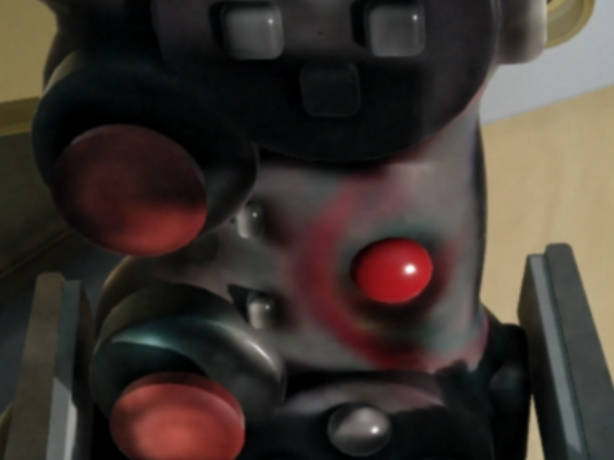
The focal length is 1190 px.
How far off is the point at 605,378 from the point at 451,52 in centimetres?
6.4

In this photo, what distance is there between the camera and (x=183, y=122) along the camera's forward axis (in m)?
0.156

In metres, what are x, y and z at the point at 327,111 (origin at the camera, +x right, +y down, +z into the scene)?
(0.003, -0.015, 0.150)

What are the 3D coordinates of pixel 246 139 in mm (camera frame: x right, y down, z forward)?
(-8, -12, 157)

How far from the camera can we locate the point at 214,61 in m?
0.151

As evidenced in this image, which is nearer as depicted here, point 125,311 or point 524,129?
point 125,311

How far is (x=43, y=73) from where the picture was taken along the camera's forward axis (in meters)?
0.167

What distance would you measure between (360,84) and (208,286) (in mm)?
47

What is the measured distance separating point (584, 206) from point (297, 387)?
0.190 m

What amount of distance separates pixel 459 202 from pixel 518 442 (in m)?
0.050

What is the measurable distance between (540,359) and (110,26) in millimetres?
88

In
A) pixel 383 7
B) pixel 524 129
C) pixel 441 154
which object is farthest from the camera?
pixel 524 129

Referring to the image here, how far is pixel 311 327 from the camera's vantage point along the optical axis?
0.180 m

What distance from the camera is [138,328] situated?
178 mm

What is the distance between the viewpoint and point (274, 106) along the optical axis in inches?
6.06

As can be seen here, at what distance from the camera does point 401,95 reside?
15.1 centimetres

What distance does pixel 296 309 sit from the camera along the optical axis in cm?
17.8

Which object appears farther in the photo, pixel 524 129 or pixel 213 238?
pixel 524 129

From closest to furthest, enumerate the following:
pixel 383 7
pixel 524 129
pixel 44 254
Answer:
pixel 383 7 → pixel 44 254 → pixel 524 129

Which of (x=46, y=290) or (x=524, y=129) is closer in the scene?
(x=46, y=290)

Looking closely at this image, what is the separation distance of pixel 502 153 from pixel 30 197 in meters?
0.127

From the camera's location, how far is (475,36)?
14.6 centimetres

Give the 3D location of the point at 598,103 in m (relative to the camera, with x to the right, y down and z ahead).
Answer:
(0.079, -0.034, 0.326)
